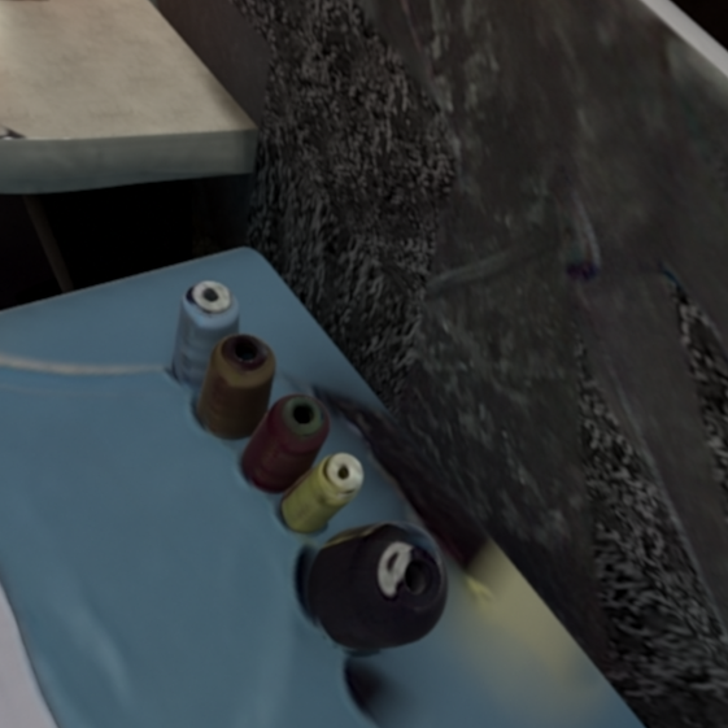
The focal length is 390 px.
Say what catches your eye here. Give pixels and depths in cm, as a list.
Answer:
- large black thread cone [399,565]: 23.8 cm
- maroon thread cone [299,418]: 29.9 cm
- yellow thread cone [323,504]: 26.8 cm
- brown thread cone [244,369]: 28.3 cm

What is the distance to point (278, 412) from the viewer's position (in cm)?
27.7

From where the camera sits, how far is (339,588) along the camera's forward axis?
0.258 metres

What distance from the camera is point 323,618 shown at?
28.2cm

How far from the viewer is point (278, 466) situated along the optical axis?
0.296 metres

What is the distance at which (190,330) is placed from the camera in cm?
30.9

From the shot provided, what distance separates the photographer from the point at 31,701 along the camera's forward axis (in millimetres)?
240

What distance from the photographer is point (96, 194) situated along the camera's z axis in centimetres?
48.5
